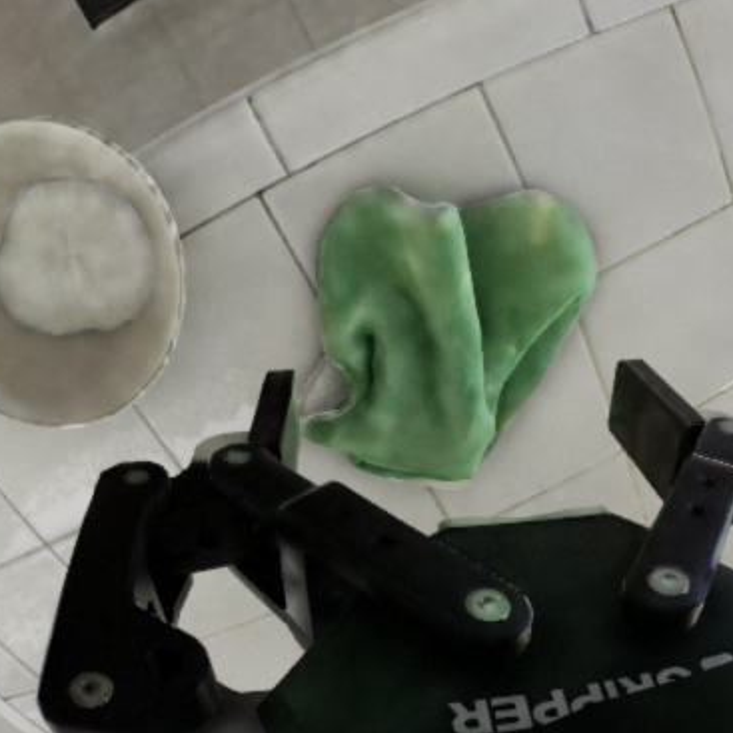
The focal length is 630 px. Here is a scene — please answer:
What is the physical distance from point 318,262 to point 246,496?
0.192 meters

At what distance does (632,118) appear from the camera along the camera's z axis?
27.2cm

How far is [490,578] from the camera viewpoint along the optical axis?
0.078 m

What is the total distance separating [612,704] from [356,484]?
12.03 inches

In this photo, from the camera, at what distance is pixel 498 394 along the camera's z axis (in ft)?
1.027

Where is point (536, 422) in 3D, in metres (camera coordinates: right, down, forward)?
(0.094, 0.031, 0.338)

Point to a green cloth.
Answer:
(440, 318)

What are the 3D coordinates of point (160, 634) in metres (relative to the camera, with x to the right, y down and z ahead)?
(-0.027, 0.035, 0.075)

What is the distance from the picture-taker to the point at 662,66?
0.261 metres

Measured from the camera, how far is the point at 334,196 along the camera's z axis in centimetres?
27.7

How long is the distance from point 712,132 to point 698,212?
0.044 meters

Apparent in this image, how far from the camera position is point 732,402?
0.349m

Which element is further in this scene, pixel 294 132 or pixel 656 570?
pixel 294 132

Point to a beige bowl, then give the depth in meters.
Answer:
[24,276], 0.258 meters

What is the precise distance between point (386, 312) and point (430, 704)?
0.734ft

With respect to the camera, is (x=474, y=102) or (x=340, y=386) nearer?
(x=474, y=102)

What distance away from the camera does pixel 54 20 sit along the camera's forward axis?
964mm

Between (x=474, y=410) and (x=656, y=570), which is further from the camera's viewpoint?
(x=474, y=410)

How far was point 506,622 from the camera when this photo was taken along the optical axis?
71 mm
